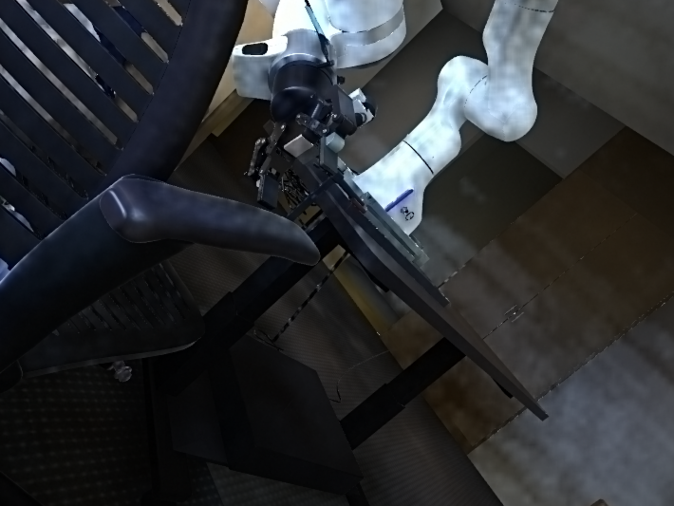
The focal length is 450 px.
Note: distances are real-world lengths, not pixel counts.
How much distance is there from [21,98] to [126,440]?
3.122 ft

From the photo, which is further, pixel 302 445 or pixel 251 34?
pixel 251 34

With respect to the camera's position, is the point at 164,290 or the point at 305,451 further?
the point at 305,451

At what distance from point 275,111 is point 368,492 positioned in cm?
173.5

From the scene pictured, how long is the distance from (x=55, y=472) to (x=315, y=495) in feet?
2.94

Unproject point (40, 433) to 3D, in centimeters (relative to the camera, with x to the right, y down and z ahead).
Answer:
(-60.3, 36.6, 90.4)

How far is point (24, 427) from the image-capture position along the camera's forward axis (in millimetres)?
885

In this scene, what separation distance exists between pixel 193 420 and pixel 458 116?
0.96 m

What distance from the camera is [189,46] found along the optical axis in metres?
0.30

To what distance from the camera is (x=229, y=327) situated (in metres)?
1.05

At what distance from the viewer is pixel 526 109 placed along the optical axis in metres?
0.92

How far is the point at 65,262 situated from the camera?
11.88 inches

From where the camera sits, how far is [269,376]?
4.508 feet

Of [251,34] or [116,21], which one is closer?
[116,21]

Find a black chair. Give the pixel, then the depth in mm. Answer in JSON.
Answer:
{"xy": [121, 271], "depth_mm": 309}

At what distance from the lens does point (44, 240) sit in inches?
12.57

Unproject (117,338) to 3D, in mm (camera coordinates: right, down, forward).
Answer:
(-260, 101, 528)

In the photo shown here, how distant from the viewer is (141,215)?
0.910 feet
